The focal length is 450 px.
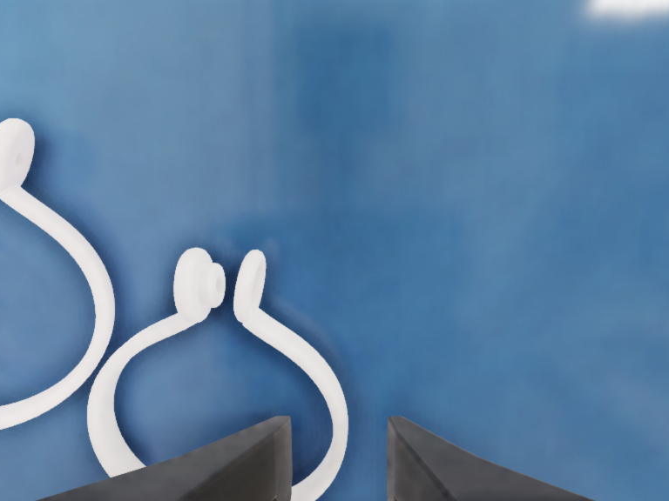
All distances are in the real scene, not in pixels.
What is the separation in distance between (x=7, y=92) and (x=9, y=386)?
0.056m

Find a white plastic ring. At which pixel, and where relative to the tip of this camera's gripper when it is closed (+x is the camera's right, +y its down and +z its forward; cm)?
(192, 294), offset (-2.4, -3.0, -0.9)

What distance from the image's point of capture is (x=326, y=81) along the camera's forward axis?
0.080 metres

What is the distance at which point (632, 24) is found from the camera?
76 millimetres

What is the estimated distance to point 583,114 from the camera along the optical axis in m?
0.079

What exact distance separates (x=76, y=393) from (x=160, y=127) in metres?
0.055

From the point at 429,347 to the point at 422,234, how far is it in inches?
0.89

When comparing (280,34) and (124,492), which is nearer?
(124,492)

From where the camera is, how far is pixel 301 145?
82 millimetres

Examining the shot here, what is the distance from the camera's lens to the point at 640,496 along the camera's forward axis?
0.091m

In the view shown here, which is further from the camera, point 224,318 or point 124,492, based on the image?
point 224,318

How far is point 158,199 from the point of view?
0.085 metres

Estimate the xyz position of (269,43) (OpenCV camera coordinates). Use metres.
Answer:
(-0.011, -0.036, 0.079)

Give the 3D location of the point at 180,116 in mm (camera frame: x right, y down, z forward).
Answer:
(-27, -24, 82)

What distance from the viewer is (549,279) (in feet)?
0.276

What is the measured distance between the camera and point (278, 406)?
9.0cm

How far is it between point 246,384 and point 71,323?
35mm
